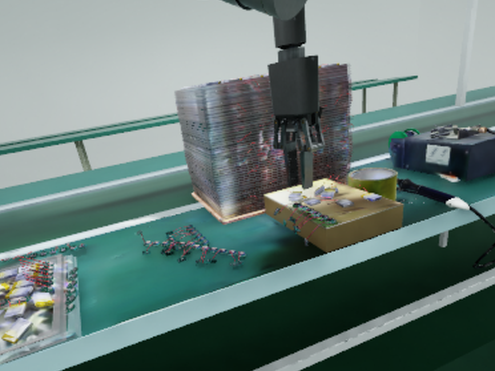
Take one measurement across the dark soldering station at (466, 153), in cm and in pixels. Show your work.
Actual size ≈ 11.6 cm
Edges: (465, 181), (467, 127)
Size in the image = sqrt((467 - 465)^2 + (181 - 127)^2) = 54 px
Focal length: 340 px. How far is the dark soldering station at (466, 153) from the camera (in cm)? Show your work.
Depth = focal length * actual size / size in the image = 340 * 11.6 / 54 = 73.0 cm
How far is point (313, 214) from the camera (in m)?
0.524
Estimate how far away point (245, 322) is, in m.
1.532
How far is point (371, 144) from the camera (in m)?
1.157
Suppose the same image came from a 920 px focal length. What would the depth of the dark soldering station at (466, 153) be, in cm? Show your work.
Depth = focal length * actual size / size in the image = 920 * 11.6 / 54 = 197.6 cm
